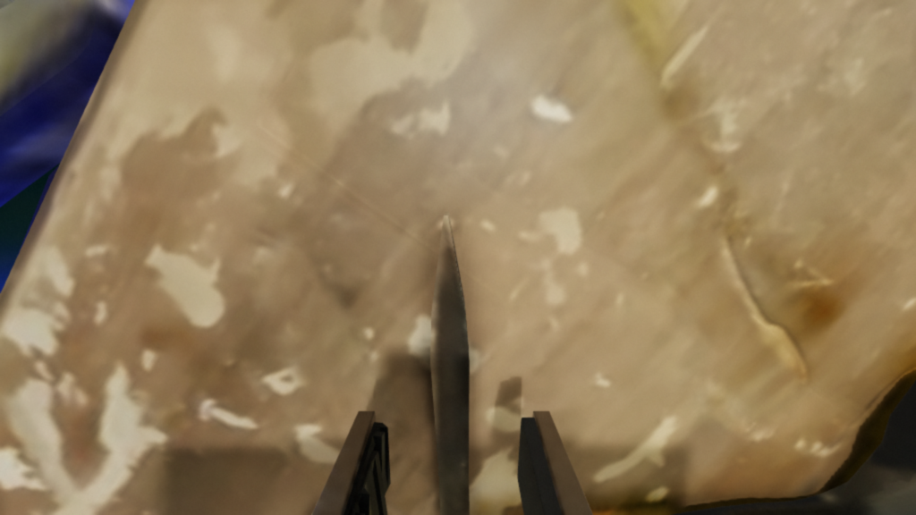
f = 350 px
how much do i slide the jaws over and up or down so they're lined up on pixel x=450, y=247
[centimeters] Positive means right and up.
[-0.1, +4.5]
to reach pixel x=840, y=507 do the jaws go right? Yes or no?
Yes
Compute the distance along the gripper's forward axis from the finger tips to pixel x=840, y=507. [centimeters]
1.6
How should I move, left or right, to get my gripper in line with pixel x=32, y=117?
left
